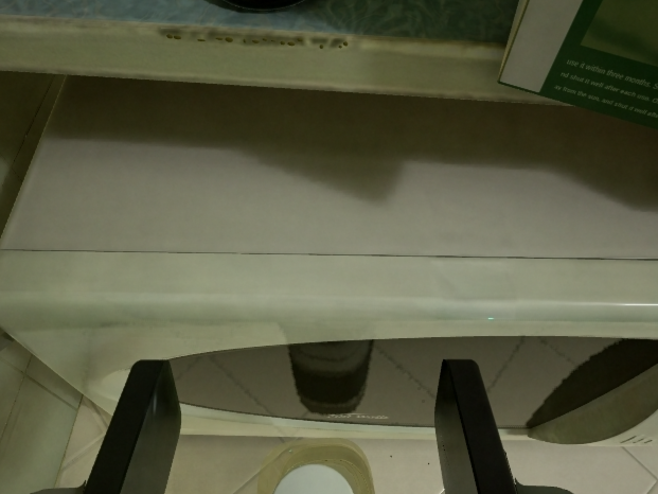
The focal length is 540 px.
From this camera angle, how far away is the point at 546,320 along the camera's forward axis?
246 mm

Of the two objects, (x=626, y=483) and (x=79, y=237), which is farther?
(x=626, y=483)

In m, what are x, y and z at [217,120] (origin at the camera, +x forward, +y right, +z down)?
(0.302, -0.062, -0.070)

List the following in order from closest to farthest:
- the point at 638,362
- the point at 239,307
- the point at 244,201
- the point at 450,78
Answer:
1. the point at 450,78
2. the point at 239,307
3. the point at 244,201
4. the point at 638,362

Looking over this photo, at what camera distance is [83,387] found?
0.341 meters

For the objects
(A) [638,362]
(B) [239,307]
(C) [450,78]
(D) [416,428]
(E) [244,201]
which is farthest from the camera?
(D) [416,428]

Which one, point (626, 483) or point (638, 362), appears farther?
point (626, 483)

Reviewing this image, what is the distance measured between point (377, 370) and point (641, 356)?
143 mm

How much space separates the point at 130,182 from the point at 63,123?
6.1 cm

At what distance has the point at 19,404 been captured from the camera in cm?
39.3

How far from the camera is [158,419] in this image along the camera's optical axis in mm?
107

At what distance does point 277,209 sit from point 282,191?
0.011 meters

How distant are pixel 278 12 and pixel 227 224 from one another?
10.8 centimetres

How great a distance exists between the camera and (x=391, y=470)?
0.455 m

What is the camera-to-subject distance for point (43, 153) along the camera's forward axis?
288 mm

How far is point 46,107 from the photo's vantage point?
15.96 inches

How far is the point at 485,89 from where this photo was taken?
0.645 ft

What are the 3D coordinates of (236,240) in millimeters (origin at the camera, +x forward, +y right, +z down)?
(260, -44, -3)

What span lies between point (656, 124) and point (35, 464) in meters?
0.460

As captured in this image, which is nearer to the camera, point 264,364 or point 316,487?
point 316,487

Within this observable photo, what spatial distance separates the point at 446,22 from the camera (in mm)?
187

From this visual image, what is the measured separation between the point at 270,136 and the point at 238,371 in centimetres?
13.8

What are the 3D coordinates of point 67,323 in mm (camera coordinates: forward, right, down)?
(258, -124, 36)
